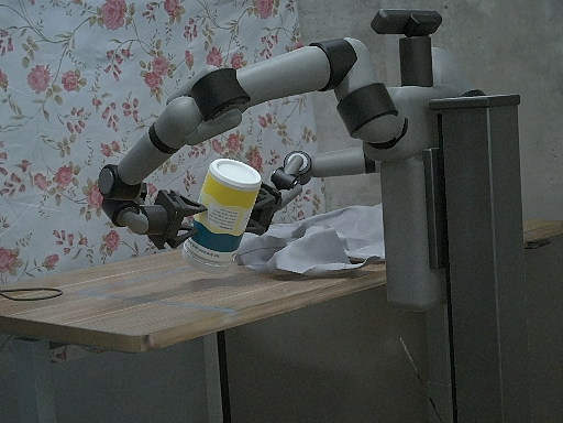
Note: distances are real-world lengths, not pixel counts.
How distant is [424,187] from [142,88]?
101.4 centimetres

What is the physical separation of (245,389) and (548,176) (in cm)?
139.1

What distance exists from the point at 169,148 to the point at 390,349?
5.305 ft

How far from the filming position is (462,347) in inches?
77.38

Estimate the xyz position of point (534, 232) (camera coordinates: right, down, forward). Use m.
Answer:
(0.640, 0.054, 2.733)

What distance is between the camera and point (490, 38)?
2.95m

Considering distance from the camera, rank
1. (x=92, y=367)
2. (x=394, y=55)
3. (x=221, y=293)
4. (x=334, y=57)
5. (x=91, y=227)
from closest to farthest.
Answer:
(x=334, y=57)
(x=221, y=293)
(x=91, y=227)
(x=394, y=55)
(x=92, y=367)

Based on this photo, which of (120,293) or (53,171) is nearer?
(120,293)

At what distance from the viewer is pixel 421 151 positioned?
1976 mm

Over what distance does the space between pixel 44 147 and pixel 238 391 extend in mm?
1543

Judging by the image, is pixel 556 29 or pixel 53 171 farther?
pixel 556 29

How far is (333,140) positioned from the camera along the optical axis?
3364 millimetres

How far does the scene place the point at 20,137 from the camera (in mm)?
2439

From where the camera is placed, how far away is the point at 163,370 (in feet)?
12.19

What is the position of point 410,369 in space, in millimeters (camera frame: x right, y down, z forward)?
(389, 475, 3252)

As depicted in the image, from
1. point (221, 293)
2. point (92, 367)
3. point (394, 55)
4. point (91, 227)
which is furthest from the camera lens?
point (92, 367)

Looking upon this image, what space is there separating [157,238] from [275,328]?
5.131 feet

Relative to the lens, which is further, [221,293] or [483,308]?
[221,293]

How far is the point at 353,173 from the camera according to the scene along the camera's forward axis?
242.7 cm

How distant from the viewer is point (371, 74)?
6.266ft

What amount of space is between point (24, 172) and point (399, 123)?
3.112 feet

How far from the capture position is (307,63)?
185.8cm

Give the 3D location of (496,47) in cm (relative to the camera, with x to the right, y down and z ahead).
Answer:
(58.6, -44.5, 294.6)
